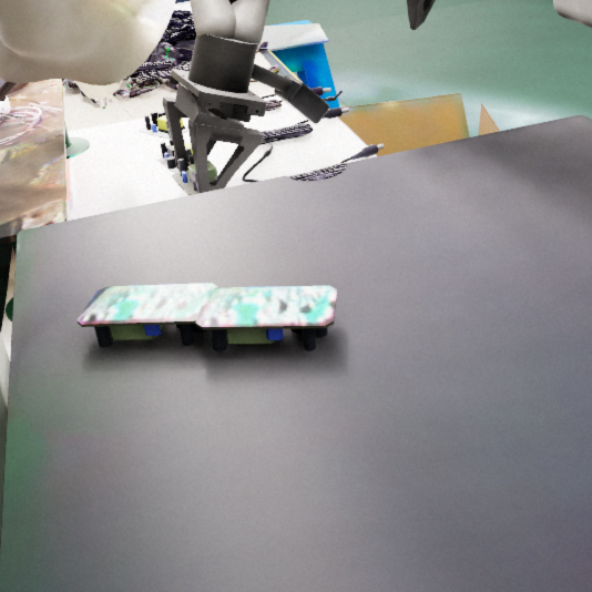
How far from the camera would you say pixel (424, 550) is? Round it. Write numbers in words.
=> thirty-one centimetres
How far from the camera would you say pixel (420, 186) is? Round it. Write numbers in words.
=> fifty-nine centimetres
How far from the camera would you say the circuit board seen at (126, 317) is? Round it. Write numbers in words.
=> forty-four centimetres
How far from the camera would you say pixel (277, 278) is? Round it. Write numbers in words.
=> fifty centimetres
